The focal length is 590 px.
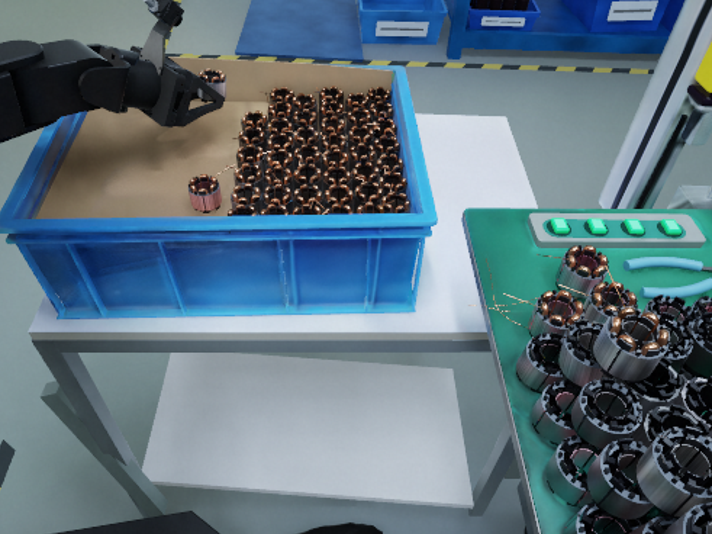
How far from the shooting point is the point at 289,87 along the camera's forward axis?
0.88 metres

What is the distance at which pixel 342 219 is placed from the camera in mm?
638

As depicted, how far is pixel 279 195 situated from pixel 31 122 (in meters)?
0.27

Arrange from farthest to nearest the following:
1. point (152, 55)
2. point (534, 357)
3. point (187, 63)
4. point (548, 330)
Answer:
point (187, 63), point (152, 55), point (548, 330), point (534, 357)

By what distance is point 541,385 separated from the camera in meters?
0.43

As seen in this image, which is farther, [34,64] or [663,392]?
[34,64]

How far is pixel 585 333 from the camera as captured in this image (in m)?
0.40

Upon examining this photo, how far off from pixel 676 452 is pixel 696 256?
0.972 ft

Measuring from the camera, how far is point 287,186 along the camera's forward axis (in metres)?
0.73

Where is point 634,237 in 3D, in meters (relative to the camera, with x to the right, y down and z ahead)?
(0.260, -0.028, 0.546)

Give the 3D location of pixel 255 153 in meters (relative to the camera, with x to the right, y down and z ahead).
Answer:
(-0.131, -0.149, 0.770)

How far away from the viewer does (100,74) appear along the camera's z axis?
0.63m

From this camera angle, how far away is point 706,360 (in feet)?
1.30

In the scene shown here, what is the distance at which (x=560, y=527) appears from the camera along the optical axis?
1.207ft

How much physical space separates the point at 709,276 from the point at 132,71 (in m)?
0.63

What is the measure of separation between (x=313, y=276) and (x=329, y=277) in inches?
0.78

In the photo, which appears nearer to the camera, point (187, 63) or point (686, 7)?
point (686, 7)
